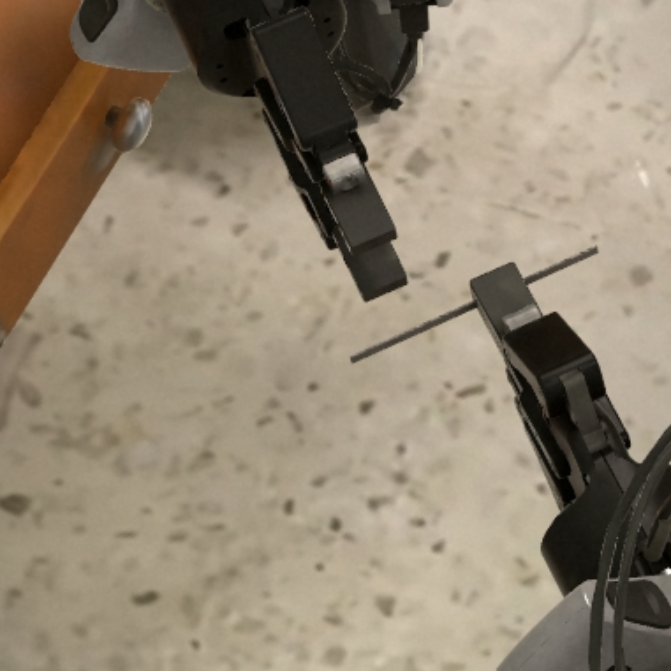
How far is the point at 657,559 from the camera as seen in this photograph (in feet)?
5.260

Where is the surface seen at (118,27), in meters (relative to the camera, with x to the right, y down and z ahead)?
(-0.101, -0.144, 1.824)

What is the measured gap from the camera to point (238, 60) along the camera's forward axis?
178.2 centimetres

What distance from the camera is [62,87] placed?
76.68 inches

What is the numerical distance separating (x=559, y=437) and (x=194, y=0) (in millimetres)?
279

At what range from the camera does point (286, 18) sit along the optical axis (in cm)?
171.2

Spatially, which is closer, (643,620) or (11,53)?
(643,620)

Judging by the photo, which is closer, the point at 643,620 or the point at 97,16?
the point at 643,620

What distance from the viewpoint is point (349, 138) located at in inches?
67.90

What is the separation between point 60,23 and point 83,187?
95mm

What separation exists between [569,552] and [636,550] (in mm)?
33

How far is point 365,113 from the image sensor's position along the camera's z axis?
2.756 m

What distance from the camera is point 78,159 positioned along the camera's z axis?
1963 millimetres

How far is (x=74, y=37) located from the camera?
1841 millimetres

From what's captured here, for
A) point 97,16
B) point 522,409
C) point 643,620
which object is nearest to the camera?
point 643,620

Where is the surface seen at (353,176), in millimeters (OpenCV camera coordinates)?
(8, -70, 1713)

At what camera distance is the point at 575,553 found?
1.625 metres

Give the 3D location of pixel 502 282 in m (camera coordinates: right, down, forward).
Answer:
(0.073, -0.023, 1.708)

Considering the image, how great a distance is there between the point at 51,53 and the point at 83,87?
0.071m

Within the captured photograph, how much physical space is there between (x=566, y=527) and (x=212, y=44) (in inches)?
11.59

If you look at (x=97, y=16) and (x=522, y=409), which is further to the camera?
(x=97, y=16)

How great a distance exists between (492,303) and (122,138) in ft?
1.066

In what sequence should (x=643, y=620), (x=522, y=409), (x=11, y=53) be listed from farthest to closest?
1. (x=11, y=53)
2. (x=522, y=409)
3. (x=643, y=620)
